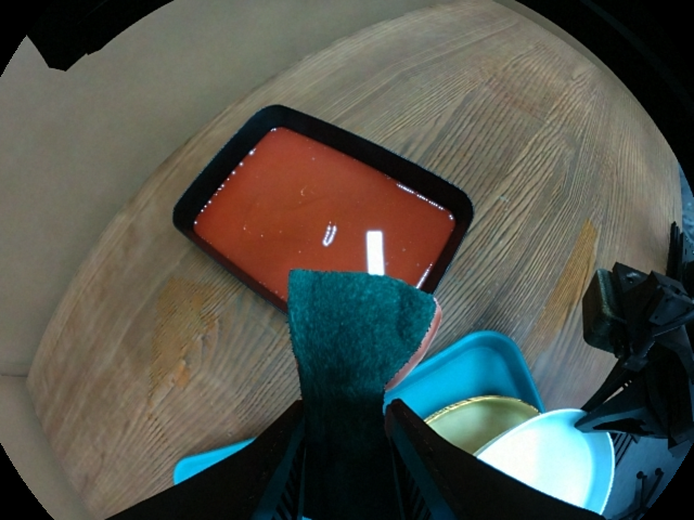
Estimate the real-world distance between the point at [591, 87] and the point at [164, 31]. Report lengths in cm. ~83.3 centimeters
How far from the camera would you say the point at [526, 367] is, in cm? I'd estimate 21.1 centimeters.
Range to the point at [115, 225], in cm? Depth: 29.8 centimeters.
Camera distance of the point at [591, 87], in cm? I'd say 35.9 centimeters.
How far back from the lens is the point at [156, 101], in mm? Around 245 millimeters.
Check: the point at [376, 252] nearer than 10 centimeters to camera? no
